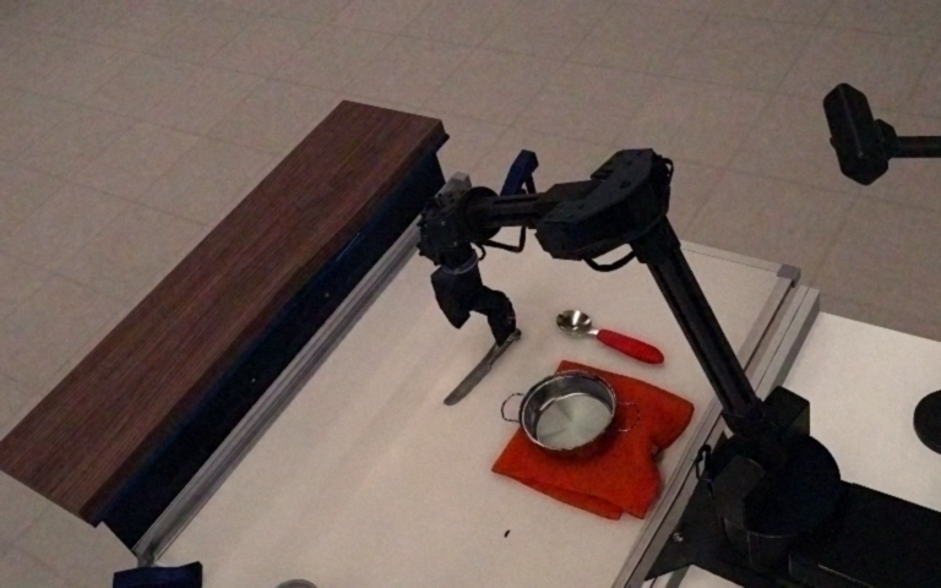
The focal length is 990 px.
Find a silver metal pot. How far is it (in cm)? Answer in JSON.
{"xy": [576, 430], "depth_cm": 101.4}
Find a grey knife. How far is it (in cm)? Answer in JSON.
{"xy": [483, 370], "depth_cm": 111.3}
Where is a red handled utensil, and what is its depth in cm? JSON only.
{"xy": [567, 319], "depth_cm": 113.2}
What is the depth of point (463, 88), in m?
2.839
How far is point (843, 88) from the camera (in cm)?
73.2
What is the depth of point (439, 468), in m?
1.039
